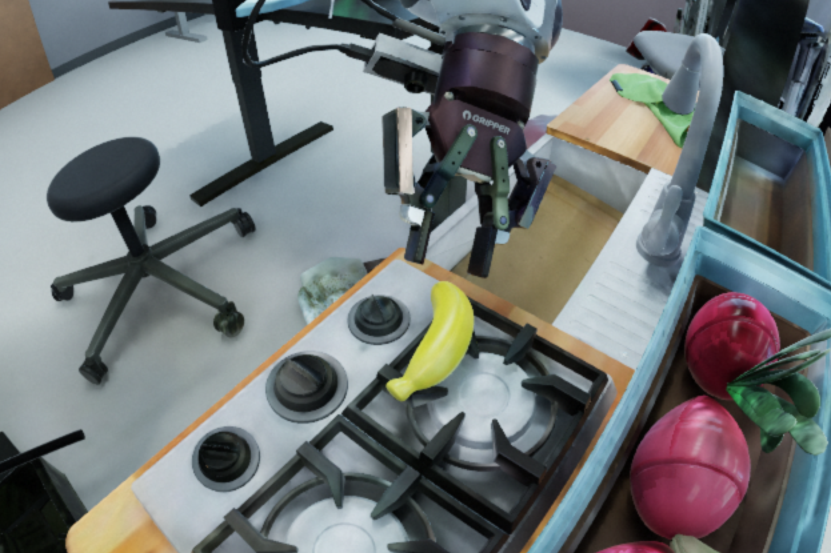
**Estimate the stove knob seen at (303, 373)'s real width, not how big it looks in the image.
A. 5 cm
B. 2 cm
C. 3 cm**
A

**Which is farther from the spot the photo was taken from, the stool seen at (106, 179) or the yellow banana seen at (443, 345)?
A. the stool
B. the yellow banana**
A

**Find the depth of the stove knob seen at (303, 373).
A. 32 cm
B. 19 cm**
A

